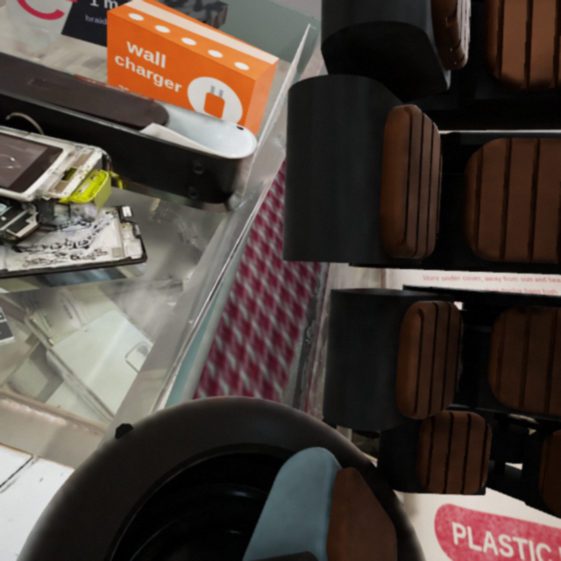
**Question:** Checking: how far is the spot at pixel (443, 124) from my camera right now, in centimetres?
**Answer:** That's 7.5cm.

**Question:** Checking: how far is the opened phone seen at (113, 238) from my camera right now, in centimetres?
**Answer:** That's 44.5cm.

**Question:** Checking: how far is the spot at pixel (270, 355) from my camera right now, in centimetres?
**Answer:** That's 175.6cm.

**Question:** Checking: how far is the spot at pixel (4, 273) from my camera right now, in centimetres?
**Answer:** That's 38.7cm.

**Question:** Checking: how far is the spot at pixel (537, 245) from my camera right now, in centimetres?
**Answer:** That's 6.3cm.

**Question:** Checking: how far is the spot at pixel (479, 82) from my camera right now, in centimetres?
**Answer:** That's 6.4cm.

